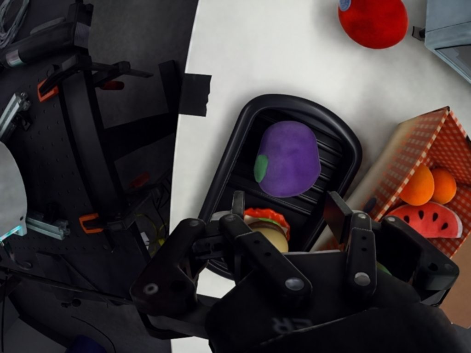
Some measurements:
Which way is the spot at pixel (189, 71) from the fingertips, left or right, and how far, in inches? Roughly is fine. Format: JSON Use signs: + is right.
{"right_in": -4}

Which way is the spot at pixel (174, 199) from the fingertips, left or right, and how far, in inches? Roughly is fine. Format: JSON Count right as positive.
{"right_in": -5}

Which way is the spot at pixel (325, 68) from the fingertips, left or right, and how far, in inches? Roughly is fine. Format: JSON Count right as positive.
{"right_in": 3}

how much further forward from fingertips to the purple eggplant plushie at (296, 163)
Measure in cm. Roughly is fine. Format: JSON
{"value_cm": 5}

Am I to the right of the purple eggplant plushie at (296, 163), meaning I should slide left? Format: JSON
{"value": false}

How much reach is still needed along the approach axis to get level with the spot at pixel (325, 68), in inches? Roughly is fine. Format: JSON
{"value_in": 5}

